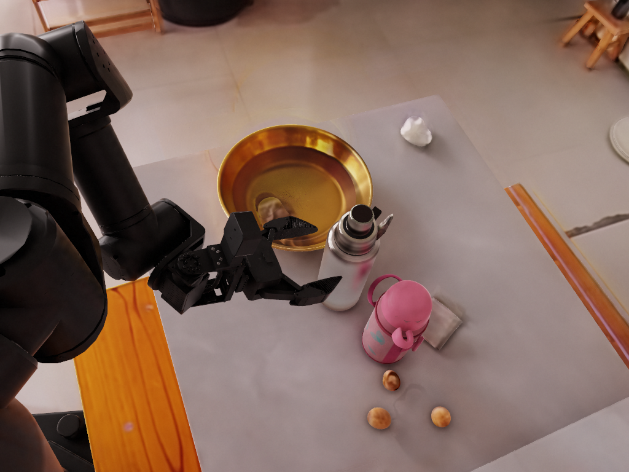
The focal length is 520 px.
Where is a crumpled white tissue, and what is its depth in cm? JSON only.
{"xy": [419, 132], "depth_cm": 120.8}
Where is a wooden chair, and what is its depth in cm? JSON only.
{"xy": [123, 18], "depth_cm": 232.6}
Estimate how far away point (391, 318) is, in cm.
80.0
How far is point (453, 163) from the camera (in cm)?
121.2
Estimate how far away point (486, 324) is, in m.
1.008
